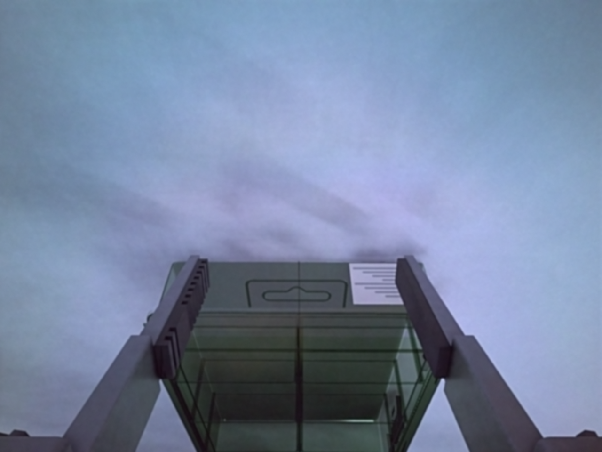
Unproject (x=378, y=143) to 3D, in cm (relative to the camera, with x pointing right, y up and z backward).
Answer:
(3.0, 3.2, -15.9)

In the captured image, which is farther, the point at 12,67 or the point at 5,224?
the point at 5,224

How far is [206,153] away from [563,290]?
197 millimetres

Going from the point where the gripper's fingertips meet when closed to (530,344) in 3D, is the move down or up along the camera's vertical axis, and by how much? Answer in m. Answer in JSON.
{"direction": "down", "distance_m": 0.056}

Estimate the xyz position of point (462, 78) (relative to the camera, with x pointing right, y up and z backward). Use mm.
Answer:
(56, 51, -141)

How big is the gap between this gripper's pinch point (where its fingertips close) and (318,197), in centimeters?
3.3

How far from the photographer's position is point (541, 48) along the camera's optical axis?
0.441 ft

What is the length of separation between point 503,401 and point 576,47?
0.381ft

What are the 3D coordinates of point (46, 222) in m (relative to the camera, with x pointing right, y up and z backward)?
(-0.117, 0.002, -0.188)

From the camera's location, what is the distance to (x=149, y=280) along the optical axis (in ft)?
0.71

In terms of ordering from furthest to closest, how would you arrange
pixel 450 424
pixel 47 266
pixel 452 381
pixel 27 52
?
pixel 450 424
pixel 47 266
pixel 27 52
pixel 452 381

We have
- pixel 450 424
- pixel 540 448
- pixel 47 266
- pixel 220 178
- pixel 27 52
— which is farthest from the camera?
pixel 450 424

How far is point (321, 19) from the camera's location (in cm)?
12.9

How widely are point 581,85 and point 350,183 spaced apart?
0.09 meters

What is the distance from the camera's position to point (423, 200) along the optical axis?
17.8cm

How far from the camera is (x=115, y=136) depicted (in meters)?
0.16

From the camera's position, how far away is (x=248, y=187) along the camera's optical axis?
0.17 metres

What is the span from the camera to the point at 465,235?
0.629ft

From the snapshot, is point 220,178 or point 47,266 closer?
point 220,178

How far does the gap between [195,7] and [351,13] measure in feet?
0.16

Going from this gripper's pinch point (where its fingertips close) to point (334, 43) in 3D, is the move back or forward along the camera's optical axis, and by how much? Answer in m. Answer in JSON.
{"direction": "back", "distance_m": 0.031}

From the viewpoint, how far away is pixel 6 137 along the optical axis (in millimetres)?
158

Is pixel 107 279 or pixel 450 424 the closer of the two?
pixel 107 279

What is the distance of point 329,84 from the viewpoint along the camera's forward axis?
143 mm

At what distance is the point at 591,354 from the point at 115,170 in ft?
0.98

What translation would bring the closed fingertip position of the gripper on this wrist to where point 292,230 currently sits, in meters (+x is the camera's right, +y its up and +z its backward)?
(-0.004, 0.015, -0.026)

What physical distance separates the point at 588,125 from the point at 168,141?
15.9 cm
